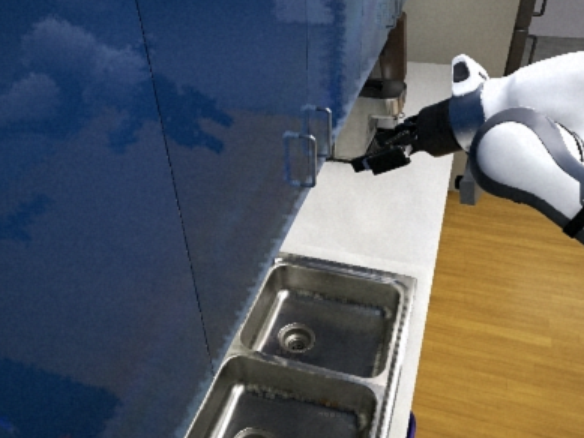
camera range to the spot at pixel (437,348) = 2.48 m
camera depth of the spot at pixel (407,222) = 1.87 m
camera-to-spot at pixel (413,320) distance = 1.52 m
